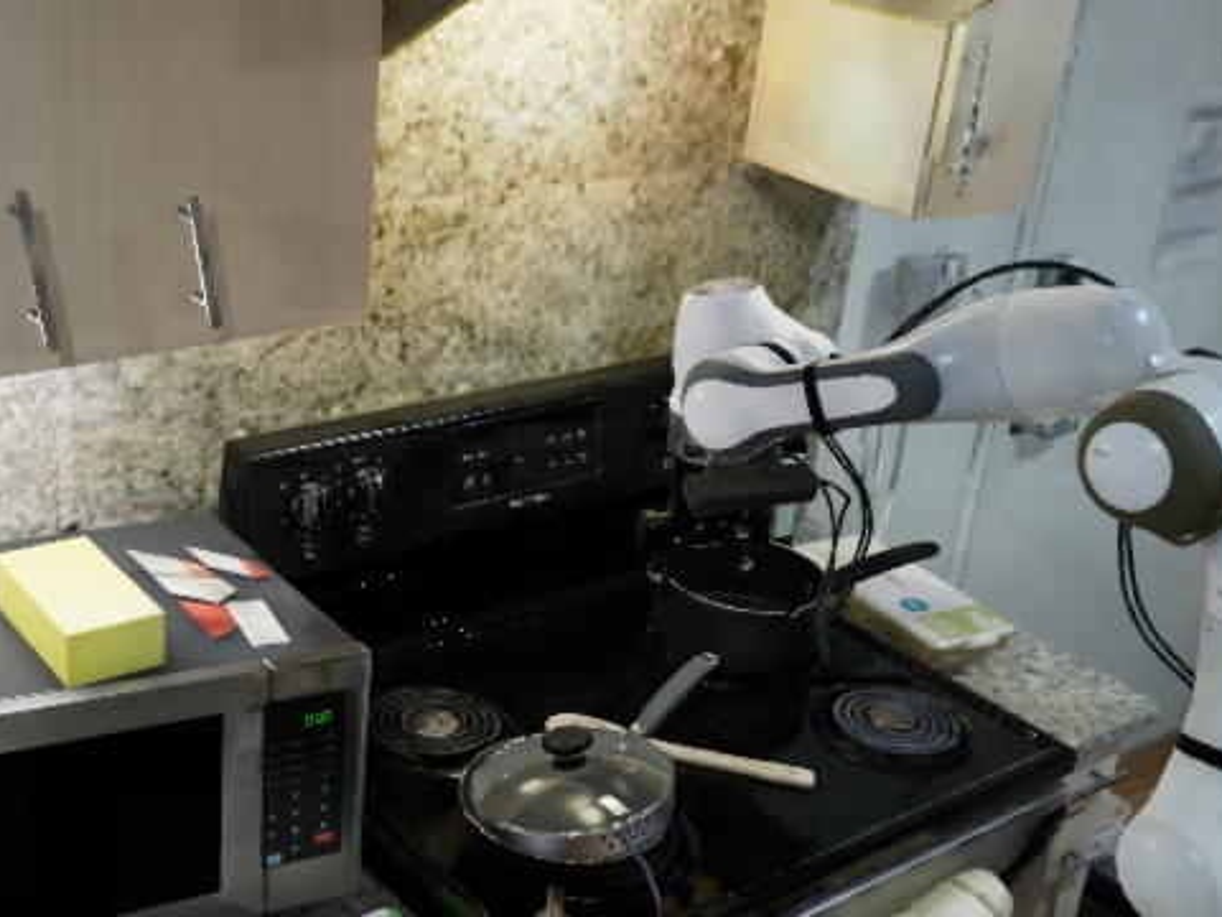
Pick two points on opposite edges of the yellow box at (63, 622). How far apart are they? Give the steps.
Real size ≈ 10.4 cm
Edge pixels: (33, 649), (121, 572)
Size in the image = √((121 - 33)² + (649 - 572)²) = 117 px
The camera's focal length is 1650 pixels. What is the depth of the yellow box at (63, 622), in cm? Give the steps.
Depth = focal length × real size / size in the image = 1650 × 10.4 / 117 = 146.7 cm
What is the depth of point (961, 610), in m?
2.165
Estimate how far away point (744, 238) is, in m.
2.219
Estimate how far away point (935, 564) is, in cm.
286.4
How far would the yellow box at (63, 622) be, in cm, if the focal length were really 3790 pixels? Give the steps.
Depth = focal length × real size / size in the image = 3790 × 10.4 / 117 = 336.9 cm
